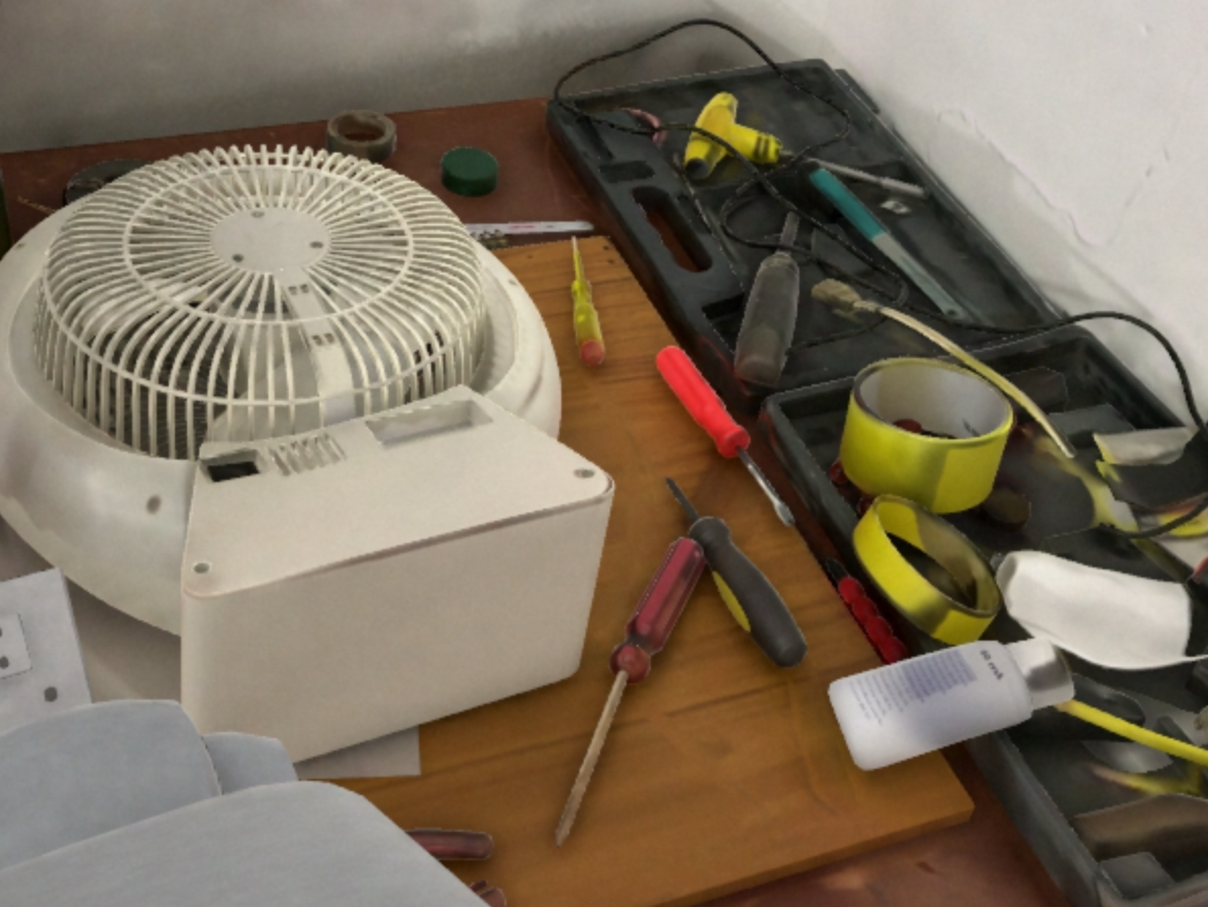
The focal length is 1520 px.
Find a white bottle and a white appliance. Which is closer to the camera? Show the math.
White bottle: pixel (991, 698), depth: about 67.0 cm
White appliance: pixel (354, 546), depth: about 59.3 cm
Depths: 59.3 < 67.0
Closer: white appliance
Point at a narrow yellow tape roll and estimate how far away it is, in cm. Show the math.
Pixel: (879, 572)
Endpoints: (860, 520), (992, 619)
Apparent span = sqrt((992 - 860)^2 + (619 - 520)^2) = 165 px
Physical span: about 7.8 cm
Distance from the camera = focal length * physical span / apparent span = 1520 * 7.8 / 165 = 71.9 cm
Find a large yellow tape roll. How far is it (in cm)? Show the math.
Pixel: (952, 403)
Endpoints: (848, 414), (1002, 452)
Apparent span = sqrt((1002 - 848)^2 + (452 - 414)^2) = 159 px
Physical span: about 8.3 cm
Distance from the camera = focal length * physical span / apparent span = 1520 * 8.3 / 159 = 79.3 cm
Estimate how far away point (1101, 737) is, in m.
0.72
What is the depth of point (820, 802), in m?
0.67
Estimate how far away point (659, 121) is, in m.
1.11
